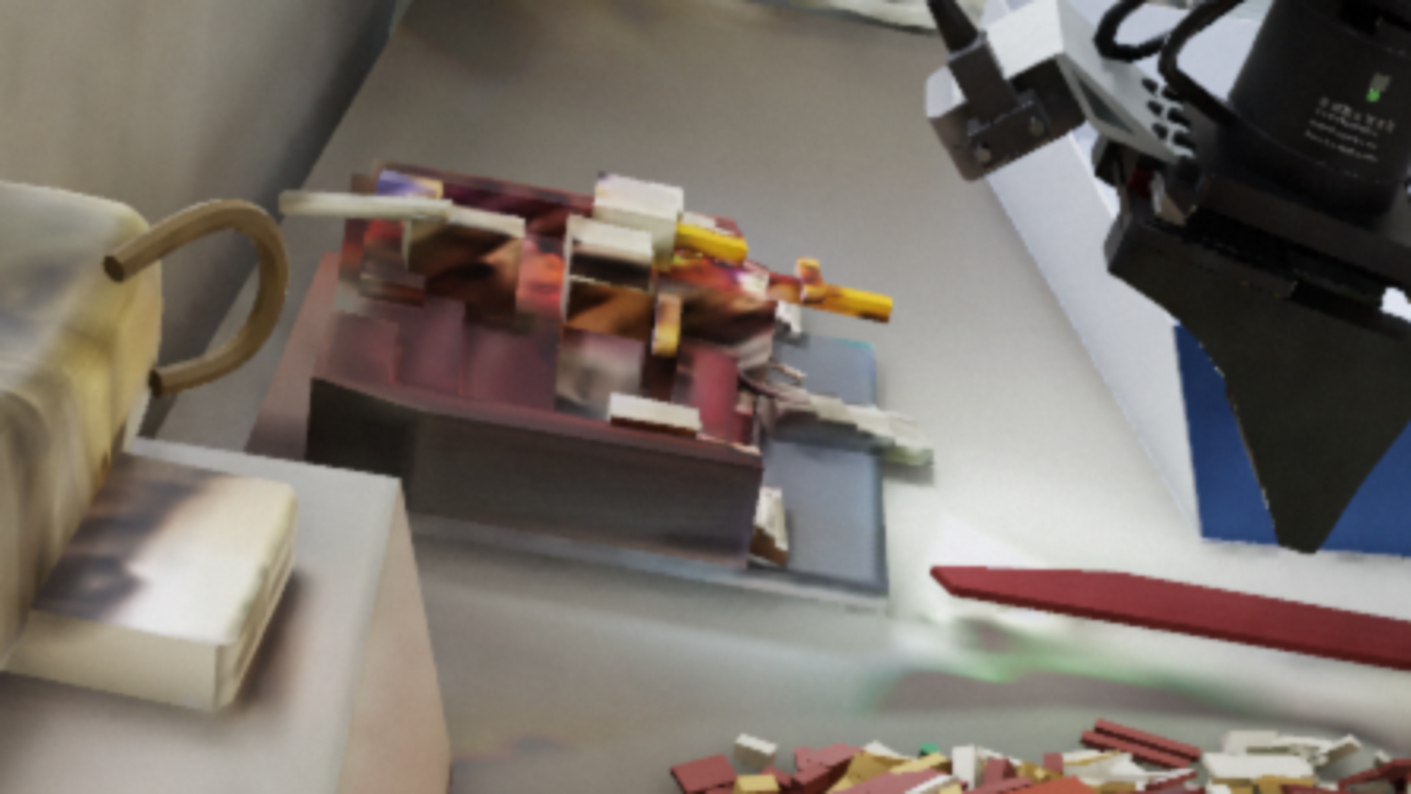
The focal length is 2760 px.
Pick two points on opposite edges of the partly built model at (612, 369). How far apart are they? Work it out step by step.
Actual span ≈ 21.2 cm
Opposite edges: (297, 317), (913, 419)
Span in pixels = √((913 − 297)² + (419 − 317)²) = 624 px
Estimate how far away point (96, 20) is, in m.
0.833
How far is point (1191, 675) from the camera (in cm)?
84.6
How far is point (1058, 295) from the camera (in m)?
1.085
